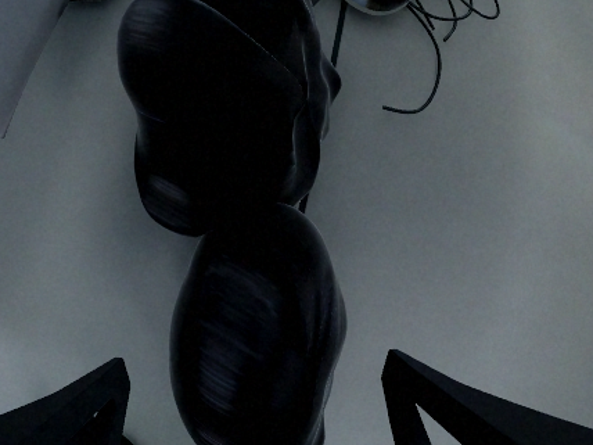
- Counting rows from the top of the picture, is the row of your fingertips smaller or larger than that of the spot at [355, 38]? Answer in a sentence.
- The row number is larger for the fingertips.
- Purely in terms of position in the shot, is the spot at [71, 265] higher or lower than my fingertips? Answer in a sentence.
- In the shot, the spot at [71, 265] appears higher than the fingertips.
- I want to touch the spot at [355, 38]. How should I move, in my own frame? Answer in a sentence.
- Head 63 mm to the right, 129 mm up and 131 mm forward.
